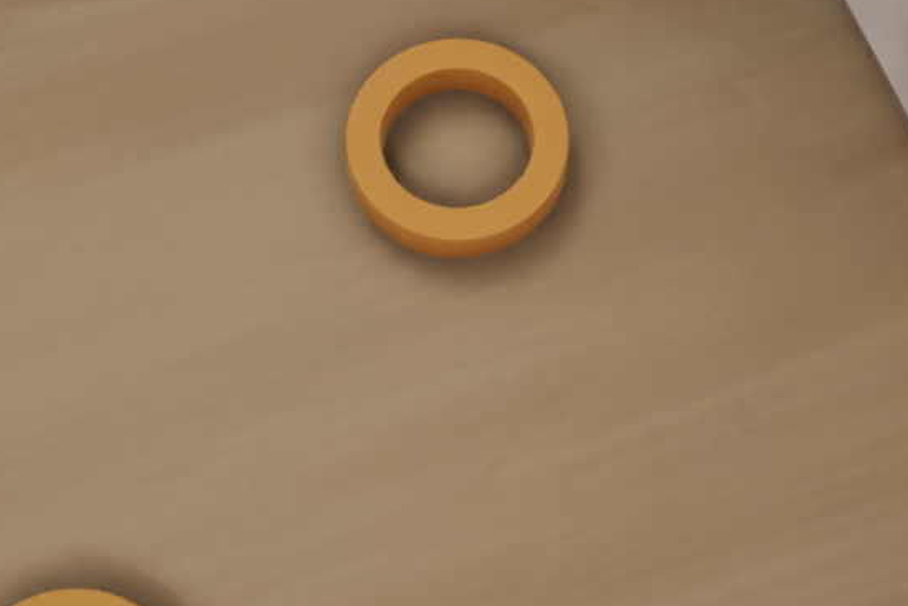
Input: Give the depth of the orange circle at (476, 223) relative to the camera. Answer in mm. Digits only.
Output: 290
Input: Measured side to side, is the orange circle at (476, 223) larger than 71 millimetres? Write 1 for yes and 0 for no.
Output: 0
